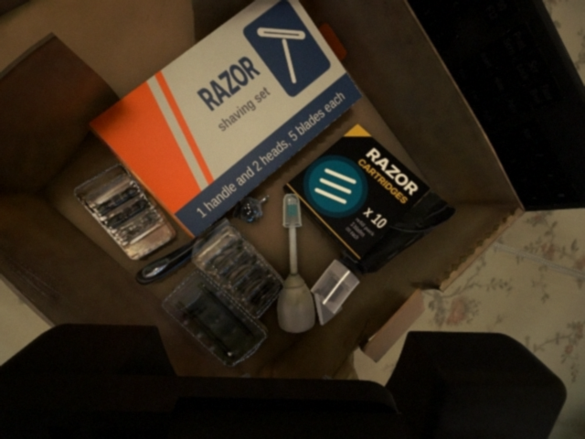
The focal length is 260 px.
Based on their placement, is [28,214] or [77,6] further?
[77,6]

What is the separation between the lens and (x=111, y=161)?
217 millimetres

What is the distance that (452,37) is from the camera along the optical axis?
18.9 cm

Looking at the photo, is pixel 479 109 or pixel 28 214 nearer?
pixel 28 214

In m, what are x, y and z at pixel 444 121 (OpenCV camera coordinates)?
(0.122, -0.079, 0.209)

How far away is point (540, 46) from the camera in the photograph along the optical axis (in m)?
0.161

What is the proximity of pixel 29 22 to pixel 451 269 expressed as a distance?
14.86 inches

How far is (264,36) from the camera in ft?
0.677

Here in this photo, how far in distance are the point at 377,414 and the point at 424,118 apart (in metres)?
0.241

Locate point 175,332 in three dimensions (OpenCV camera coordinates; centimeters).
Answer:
(-9.6, 9.3, 21.6)

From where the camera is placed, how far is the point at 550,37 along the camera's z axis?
0.510ft

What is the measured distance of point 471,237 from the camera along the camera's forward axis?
0.216 metres

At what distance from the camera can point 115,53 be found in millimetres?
213

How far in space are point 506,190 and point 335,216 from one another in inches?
5.25

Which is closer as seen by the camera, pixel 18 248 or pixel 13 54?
pixel 18 248

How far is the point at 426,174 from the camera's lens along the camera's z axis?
0.882 feet
